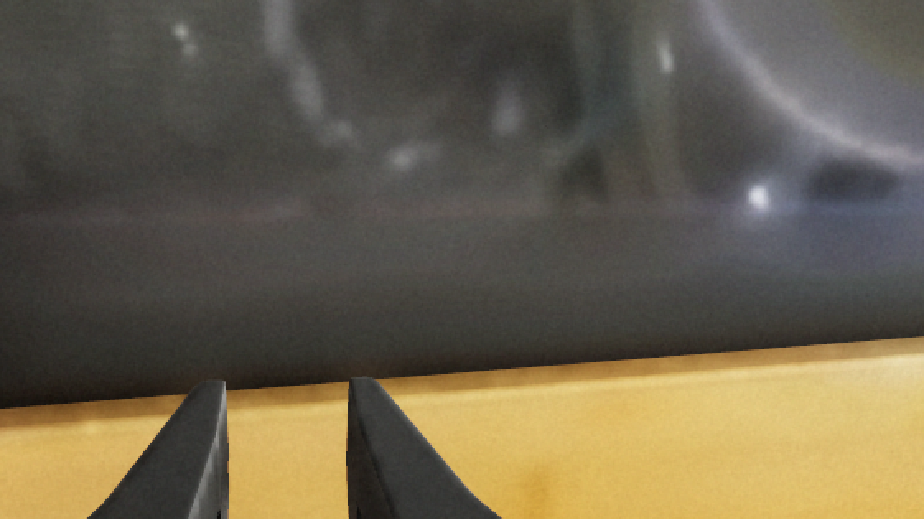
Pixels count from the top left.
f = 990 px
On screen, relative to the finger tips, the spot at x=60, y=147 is higher.
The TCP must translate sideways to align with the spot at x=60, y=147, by 0.043 m to the left.
